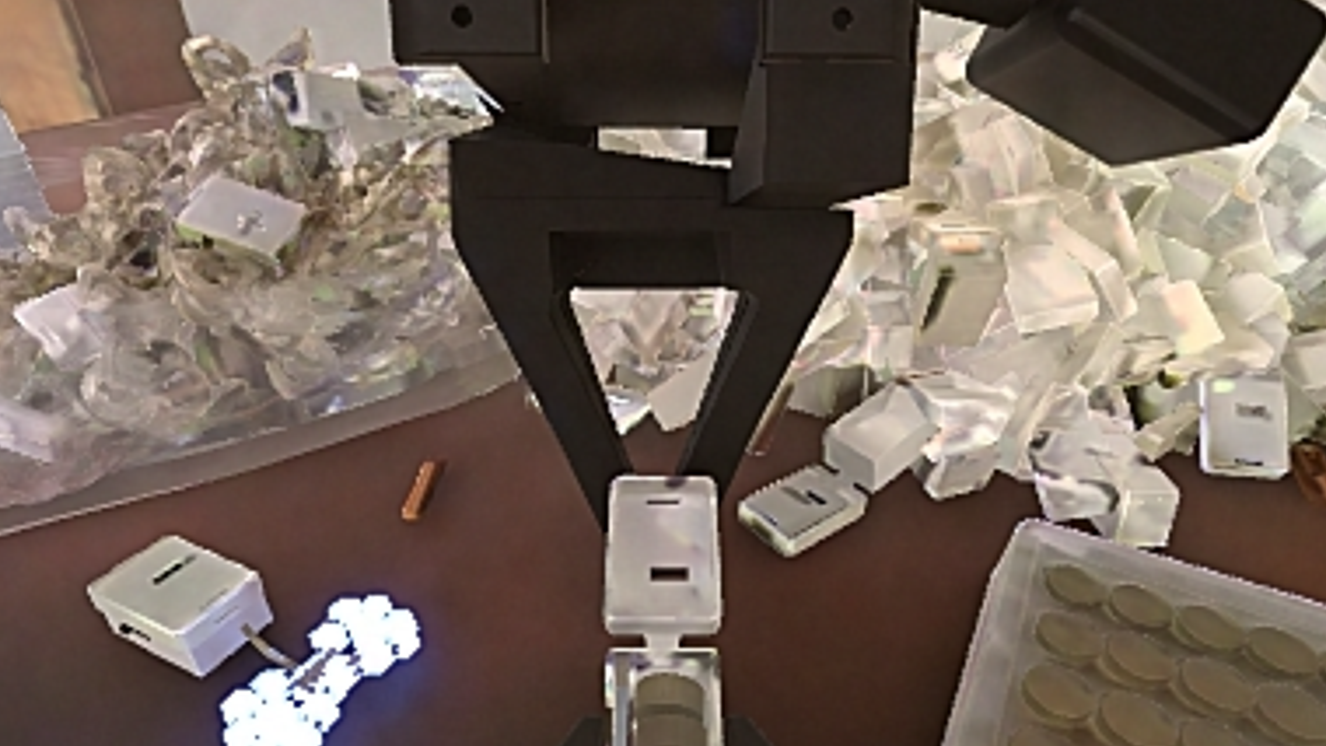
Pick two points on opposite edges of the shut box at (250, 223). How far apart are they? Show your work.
Physical size ~ 3.2 cm
Edges: (187, 199), (297, 242)
Size in pixels = sqrt((297 - 187)**2 + (242 - 199)**2) = 118 px
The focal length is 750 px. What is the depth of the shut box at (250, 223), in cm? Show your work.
Distance from the camera = focal length * physical size / size in pixels = 750 * 3.2 / 118 = 20.3 cm
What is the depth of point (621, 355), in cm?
21.8
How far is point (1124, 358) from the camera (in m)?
0.193
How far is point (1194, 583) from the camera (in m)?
0.152
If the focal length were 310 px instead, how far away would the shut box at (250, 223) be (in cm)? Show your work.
Distance from the camera = focal length * physical size / size in pixels = 310 * 3.2 / 118 = 8.4 cm
